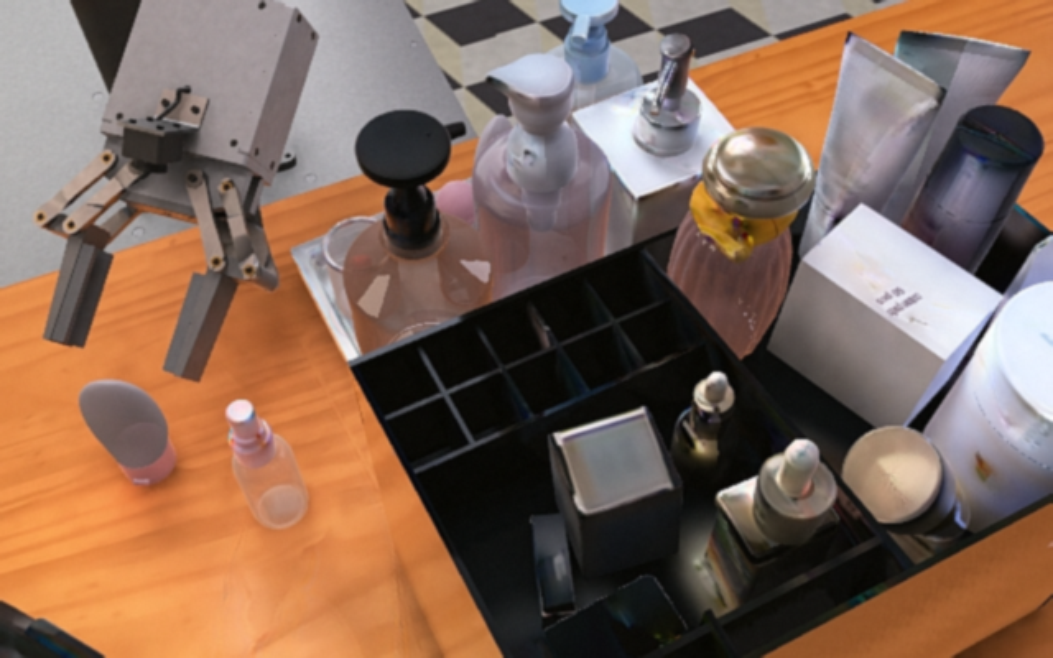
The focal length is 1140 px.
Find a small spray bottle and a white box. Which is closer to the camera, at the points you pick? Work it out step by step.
Small spray bottle: pixel (282, 477), depth ≈ 60.8 cm
White box: pixel (889, 338), depth ≈ 47.4 cm
Comparison: 47.4 < 60.8
Closer: white box
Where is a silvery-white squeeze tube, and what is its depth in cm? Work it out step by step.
Position in the image: (894, 134)
Opposite edges: (826, 136), (916, 155)
Apparent span = √((916 - 826)² + (155 - 136)²) = 92 px
True span ≈ 4.1 cm
Depth = focal length · true span / apparent span = 1140 · 4.1 / 92 = 50.8 cm
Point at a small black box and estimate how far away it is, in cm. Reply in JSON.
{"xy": [627, 497], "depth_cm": 43.6}
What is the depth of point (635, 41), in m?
1.979
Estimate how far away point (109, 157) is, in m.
0.632
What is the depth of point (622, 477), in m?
0.442
